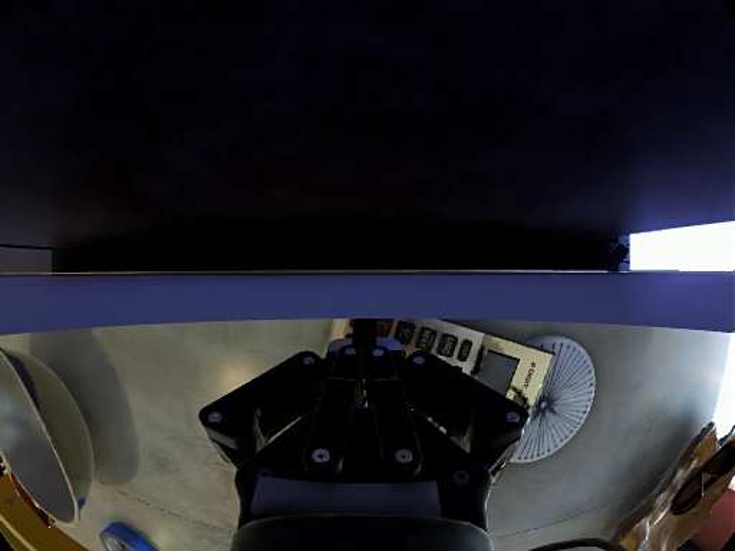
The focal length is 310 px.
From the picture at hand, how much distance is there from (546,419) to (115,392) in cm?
36.1

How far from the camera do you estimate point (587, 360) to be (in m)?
0.188

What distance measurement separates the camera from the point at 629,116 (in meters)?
0.152

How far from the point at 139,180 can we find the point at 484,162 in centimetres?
41.5

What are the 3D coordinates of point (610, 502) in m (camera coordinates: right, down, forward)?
(0.269, 0.252, 0.198)

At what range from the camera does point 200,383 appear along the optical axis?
0.198 meters

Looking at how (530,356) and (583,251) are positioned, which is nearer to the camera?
(530,356)

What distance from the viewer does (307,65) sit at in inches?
5.70

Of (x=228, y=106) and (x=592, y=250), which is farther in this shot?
(x=592, y=250)

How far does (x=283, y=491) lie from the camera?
0.073m

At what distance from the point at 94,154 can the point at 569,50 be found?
0.388 metres

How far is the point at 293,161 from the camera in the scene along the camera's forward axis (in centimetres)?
30.7

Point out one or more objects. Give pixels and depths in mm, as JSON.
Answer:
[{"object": "metal bowl", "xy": [42, 398], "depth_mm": 137}]

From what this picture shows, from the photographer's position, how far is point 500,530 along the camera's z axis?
0.650ft

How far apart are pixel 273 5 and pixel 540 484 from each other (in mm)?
373

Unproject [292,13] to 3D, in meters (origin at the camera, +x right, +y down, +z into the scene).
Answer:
(-0.034, -0.119, 0.101)

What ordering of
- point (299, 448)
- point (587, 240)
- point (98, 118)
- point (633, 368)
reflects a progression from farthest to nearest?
1. point (587, 240)
2. point (633, 368)
3. point (98, 118)
4. point (299, 448)

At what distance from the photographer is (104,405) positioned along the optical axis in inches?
7.82
